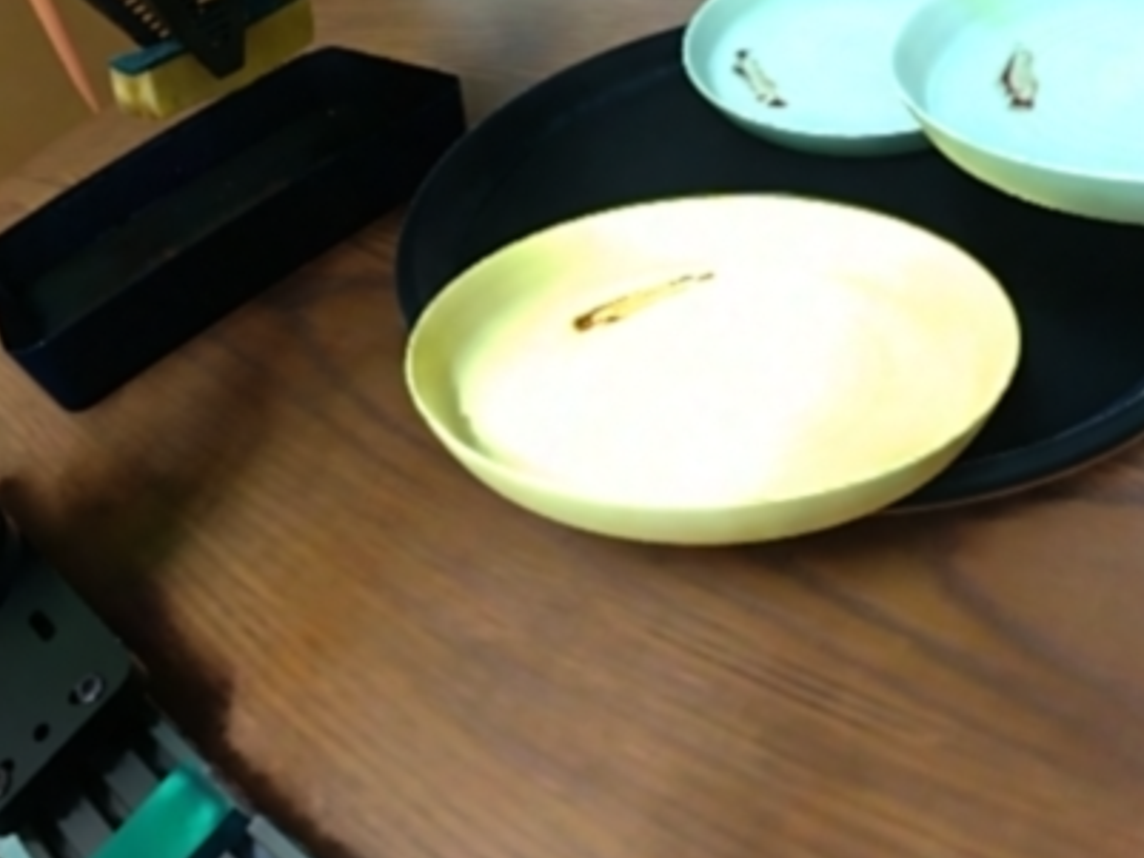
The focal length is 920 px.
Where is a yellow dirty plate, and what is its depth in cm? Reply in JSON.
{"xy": [805, 320], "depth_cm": 29.8}
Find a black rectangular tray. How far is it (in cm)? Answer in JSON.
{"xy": [289, 198], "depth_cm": 41.2}
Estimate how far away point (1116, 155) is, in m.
0.22
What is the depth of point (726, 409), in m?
0.26
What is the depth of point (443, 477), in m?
0.30
